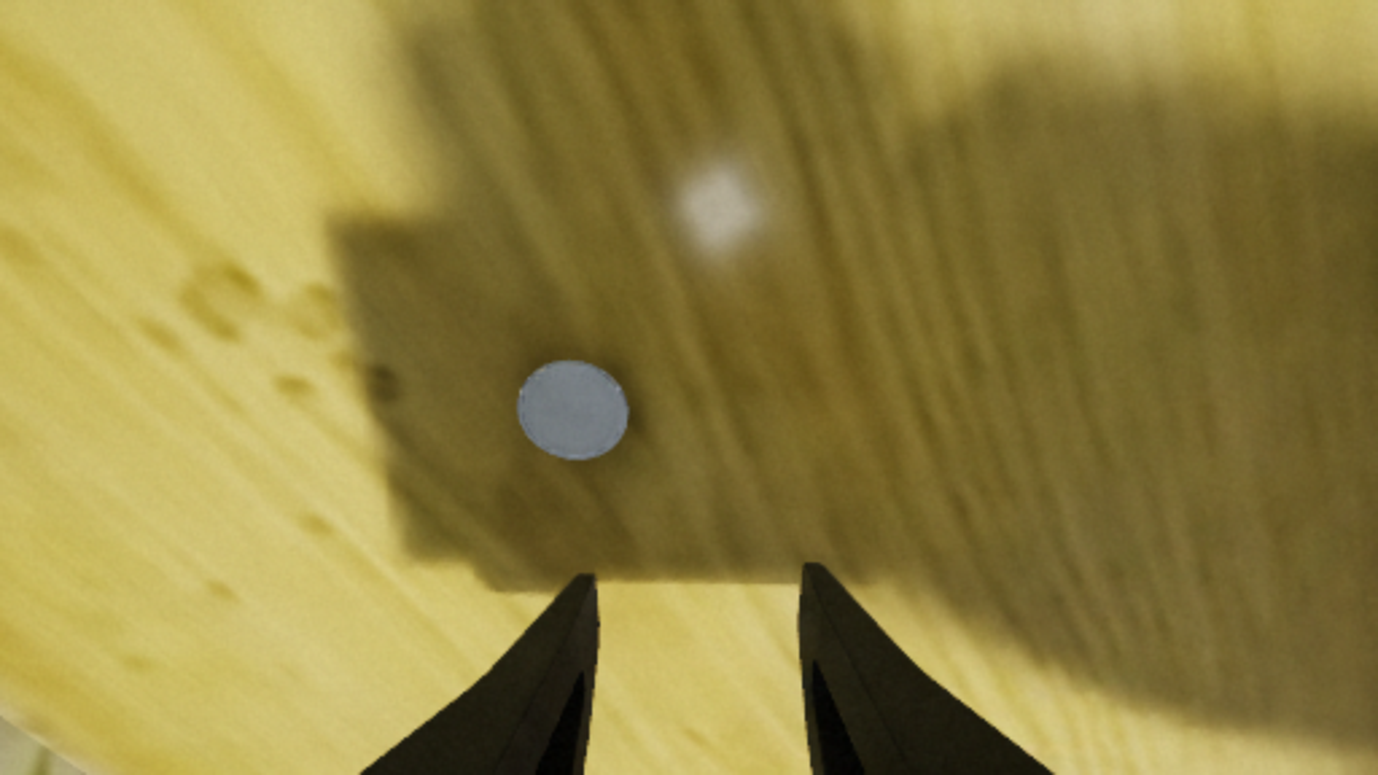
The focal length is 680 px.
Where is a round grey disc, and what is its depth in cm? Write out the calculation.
Pixel: (550, 404)
Opposite edges: (516, 410), (627, 410)
Size in the image = 627 - 516 = 111 px
Actual size ≈ 2.0 cm
Depth = focal length × actual size / size in the image = 680 × 2.0 / 111 = 12.3 cm
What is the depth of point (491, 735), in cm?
6.8
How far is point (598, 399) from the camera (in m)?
0.12
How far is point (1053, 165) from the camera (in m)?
0.10
